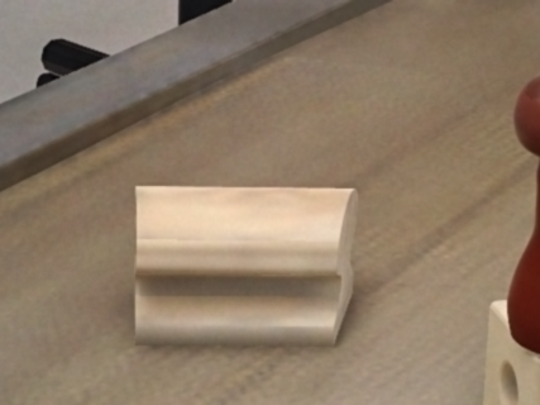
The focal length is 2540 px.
Q1. What's the range from the camera to the wooden block @ [205, 249] in inches?
A1. 22.5in

Q2. In terms of distance from the camera, by what margin does the point at [487, 96] exceed the point at [452, 276] in inches?
A2. 4.9in

Q3. How far from the wooden block @ [205, 249] is the point at [487, 96] in inches?
A3. 7.7in

Q4. Is the point at [162, 172] nearer the camera than the point at [312, 238], or is it the reverse?
A4. The point at [312, 238]

